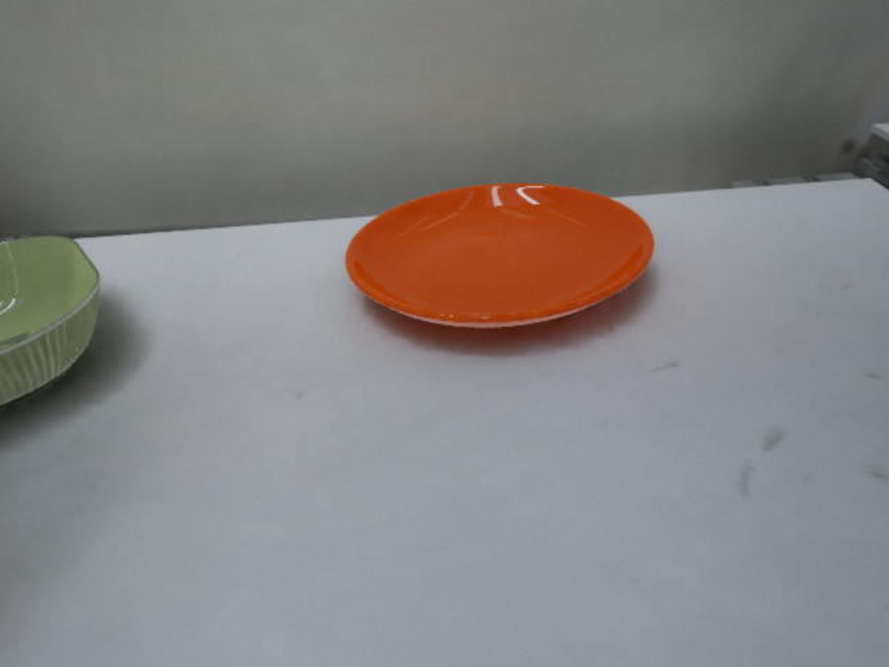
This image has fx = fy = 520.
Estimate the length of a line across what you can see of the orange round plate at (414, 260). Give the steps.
Actual span: about 14.9 cm
Opposite edges: (344, 263), (654, 246)
Apparent span = sqrt((654 - 344)^2 + (263 - 246)^2) = 310 px
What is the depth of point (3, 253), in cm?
30.8
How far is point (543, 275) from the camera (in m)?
0.26
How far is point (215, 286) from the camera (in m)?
0.31
